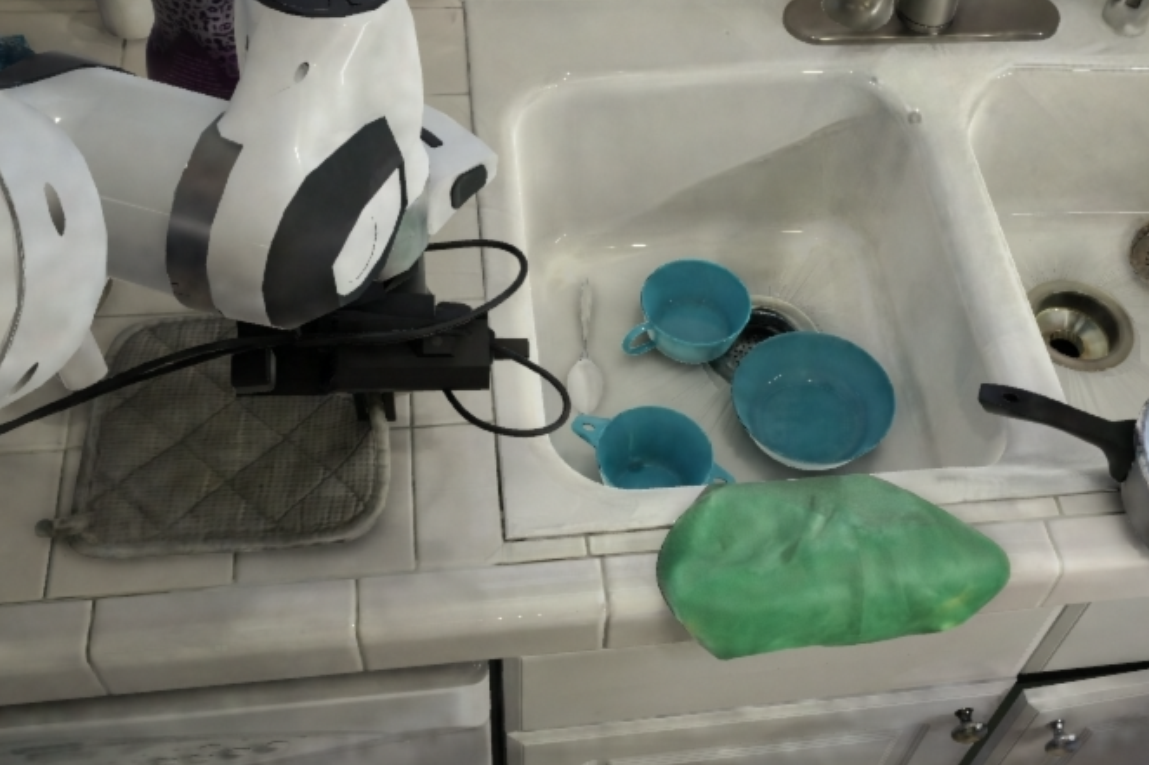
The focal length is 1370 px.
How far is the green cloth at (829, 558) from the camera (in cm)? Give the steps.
True size: about 23.0 cm
Edge pixels: (656, 579), (990, 539)
Size in the image = sqrt((990 - 656)^2 + (579 - 539)^2) = 336 px
Distance from the camera = focal length * true size / size in the image = 1370 * 23.0 / 336 = 93.8 cm
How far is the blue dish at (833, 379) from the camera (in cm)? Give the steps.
True size: about 13.5 cm
Edge pixels: (746, 431), (879, 364)
Size in the image = sqrt((879 - 746)^2 + (431 - 364)^2) = 149 px
Distance from the camera = focal length * true size / size in the image = 1370 * 13.5 / 149 = 124.1 cm
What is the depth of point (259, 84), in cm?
60.3
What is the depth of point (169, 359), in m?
0.69
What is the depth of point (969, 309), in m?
1.12
